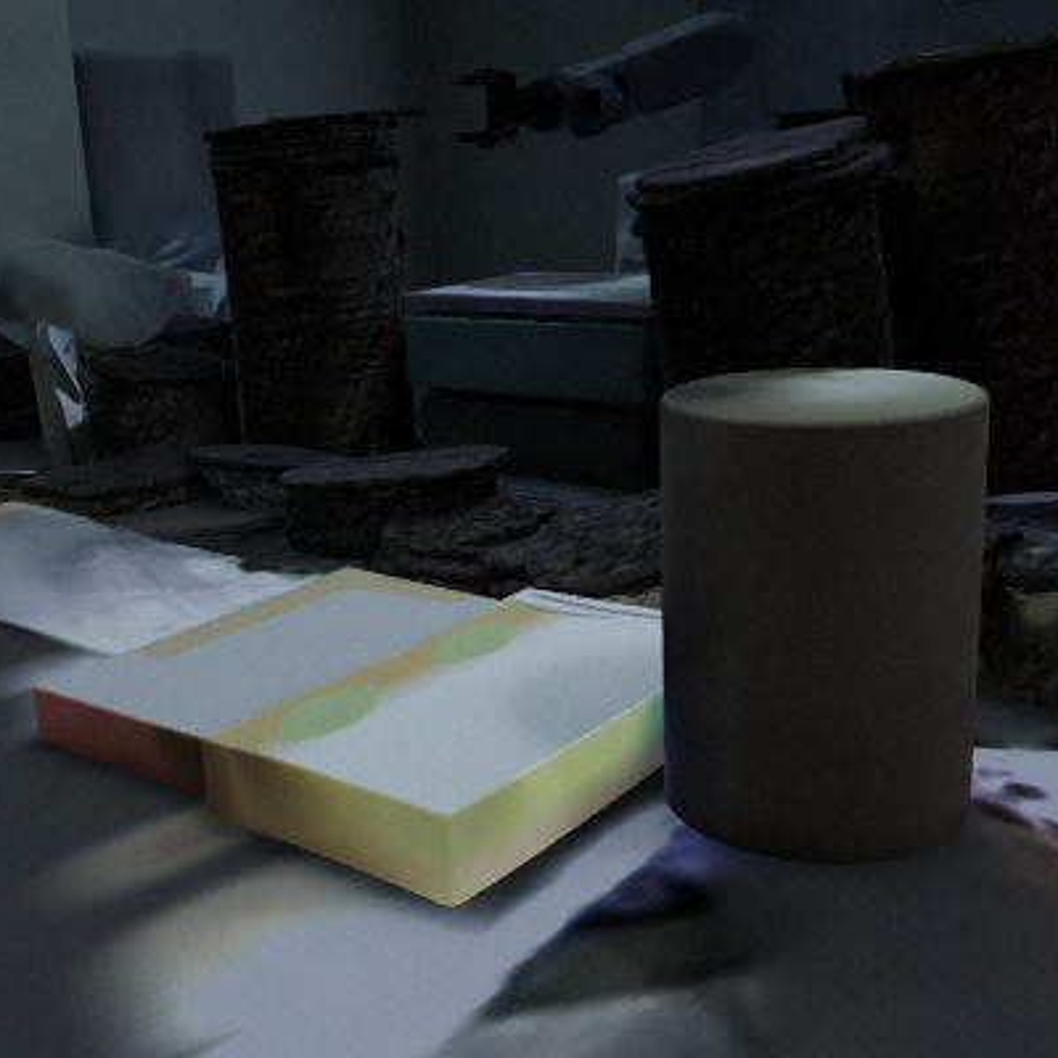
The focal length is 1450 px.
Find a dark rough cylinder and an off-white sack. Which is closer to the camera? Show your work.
Dark rough cylinder: pixel (361, 226), depth ≈ 160.4 cm
Off-white sack: pixel (112, 286), depth ≈ 188.0 cm
Compare the depths: 160.4 < 188.0
Closer to the camera: dark rough cylinder
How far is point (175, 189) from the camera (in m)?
2.621
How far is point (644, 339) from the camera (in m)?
1.383
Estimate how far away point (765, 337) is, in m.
1.224
